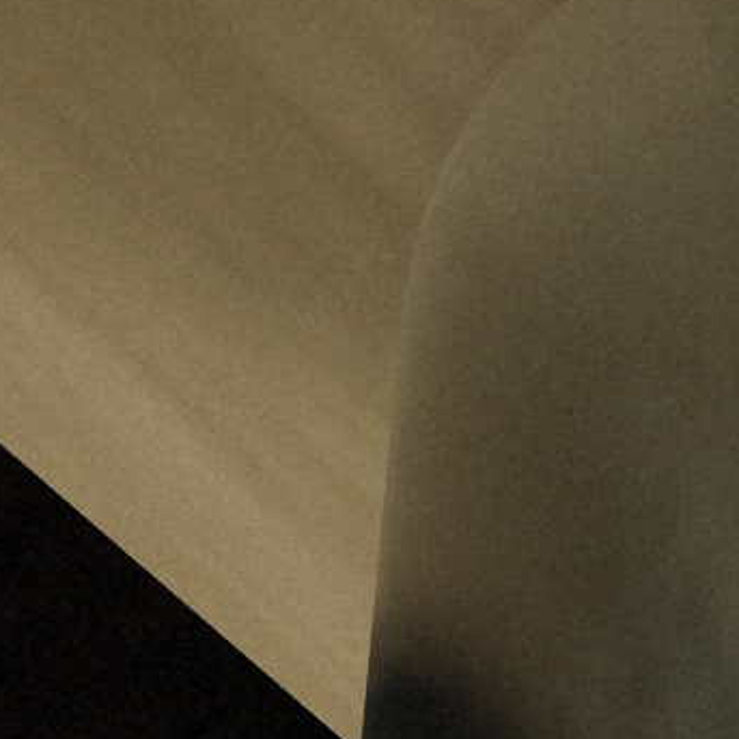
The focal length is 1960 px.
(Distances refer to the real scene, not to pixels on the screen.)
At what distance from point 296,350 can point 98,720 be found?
1063mm

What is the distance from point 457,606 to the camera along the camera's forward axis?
0.104 metres

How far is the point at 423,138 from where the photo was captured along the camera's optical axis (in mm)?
259

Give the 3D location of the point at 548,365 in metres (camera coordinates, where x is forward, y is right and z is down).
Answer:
(0.116, 0.011, 0.000)

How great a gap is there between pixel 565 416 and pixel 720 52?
0.047 m

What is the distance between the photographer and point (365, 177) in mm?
261

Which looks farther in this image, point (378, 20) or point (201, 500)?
point (201, 500)

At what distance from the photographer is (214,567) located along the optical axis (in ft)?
0.929

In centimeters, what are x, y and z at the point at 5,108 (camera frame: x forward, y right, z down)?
(26.1, -4.7, -3.4)

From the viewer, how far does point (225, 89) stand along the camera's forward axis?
25.8cm

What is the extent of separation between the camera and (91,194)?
26.4 centimetres

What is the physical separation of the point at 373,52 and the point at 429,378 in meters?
0.113

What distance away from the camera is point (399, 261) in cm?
26.5

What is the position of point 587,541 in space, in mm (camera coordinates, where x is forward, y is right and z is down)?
(91, 10, 8)

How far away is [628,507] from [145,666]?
3.976ft

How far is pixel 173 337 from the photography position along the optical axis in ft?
0.888

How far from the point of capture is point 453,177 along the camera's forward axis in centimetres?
19.4

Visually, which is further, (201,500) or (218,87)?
(201,500)

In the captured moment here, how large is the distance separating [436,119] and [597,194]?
0.125 meters

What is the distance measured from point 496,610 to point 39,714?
1238 mm
